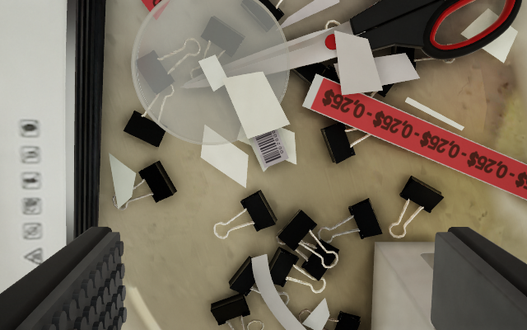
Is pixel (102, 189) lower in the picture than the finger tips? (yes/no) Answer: no
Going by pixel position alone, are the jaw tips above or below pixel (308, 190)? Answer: below
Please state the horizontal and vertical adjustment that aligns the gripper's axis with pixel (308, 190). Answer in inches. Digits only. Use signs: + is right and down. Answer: (1.1, 1.6)
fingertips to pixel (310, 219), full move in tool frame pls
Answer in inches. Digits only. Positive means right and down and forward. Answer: (1.2, 2.3, 9.7)
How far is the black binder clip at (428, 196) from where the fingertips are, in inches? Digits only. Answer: 10.8
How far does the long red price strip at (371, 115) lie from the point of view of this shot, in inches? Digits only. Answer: 14.1
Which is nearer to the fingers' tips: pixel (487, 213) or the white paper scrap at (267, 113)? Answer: white paper scrap at (267, 113)
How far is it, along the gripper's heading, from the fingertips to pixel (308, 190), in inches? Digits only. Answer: 10.1
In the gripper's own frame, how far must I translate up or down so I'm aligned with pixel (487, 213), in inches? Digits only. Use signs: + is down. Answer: 2.2
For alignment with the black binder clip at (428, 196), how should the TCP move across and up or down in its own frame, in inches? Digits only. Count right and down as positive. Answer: (4.4, 1.7)
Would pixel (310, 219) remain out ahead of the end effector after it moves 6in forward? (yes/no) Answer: yes
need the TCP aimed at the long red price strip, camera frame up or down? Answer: up
